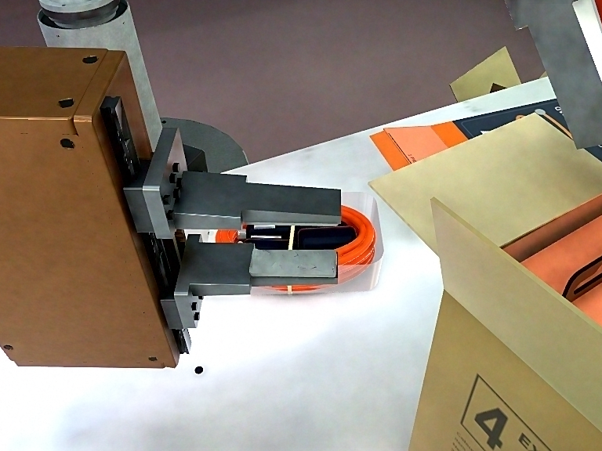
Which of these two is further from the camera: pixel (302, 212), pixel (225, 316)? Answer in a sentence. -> Pixel (225, 316) is more distant.
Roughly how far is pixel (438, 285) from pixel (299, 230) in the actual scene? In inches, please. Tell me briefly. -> Straight line: 5.0in.
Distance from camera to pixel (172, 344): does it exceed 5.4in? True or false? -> True
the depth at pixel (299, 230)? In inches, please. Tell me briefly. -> Estimated at 18.9in.
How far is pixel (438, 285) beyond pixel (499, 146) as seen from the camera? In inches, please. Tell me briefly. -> Just about 7.9in.
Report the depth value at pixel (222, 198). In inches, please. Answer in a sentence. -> The depth is 9.0in.
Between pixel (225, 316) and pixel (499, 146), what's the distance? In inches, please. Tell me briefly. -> Around 10.6in, point to point.
